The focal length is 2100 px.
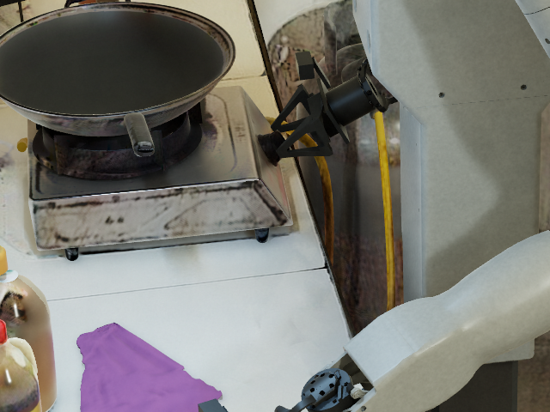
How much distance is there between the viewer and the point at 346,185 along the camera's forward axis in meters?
3.92

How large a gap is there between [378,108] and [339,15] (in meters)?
0.89

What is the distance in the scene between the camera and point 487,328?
237.1 cm

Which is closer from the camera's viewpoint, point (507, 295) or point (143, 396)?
point (507, 295)

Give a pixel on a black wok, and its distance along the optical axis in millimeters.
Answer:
(110, 83), 3128 millimeters

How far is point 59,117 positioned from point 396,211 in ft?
3.87

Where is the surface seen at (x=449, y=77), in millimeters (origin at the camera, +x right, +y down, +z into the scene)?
(217, -160, 2624)

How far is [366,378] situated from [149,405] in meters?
0.38

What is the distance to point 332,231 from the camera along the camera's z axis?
3393 millimetres

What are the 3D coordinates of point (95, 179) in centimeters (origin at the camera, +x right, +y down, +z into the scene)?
(-25.6, -3.7, 300.0)

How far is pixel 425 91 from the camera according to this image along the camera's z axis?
263.0 centimetres

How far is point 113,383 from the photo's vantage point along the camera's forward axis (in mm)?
2750

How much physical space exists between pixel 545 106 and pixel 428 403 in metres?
0.48

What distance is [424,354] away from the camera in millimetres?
2348

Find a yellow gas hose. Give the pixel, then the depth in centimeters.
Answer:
[392,269], 379.1 centimeters

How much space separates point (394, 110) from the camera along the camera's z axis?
3.85 metres

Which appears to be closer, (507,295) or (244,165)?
(507,295)

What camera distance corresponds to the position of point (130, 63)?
3.15 m

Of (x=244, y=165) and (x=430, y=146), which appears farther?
(x=244, y=165)
